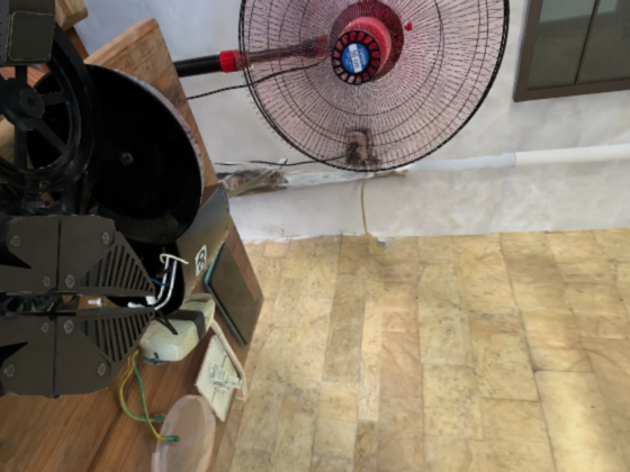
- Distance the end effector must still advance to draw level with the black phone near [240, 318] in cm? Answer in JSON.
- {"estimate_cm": 43.8}
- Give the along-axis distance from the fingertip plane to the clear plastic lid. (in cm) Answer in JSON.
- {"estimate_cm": 27.0}
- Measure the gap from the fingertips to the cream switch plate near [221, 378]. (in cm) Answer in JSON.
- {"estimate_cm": 36.6}
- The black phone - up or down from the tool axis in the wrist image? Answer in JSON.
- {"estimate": "down"}
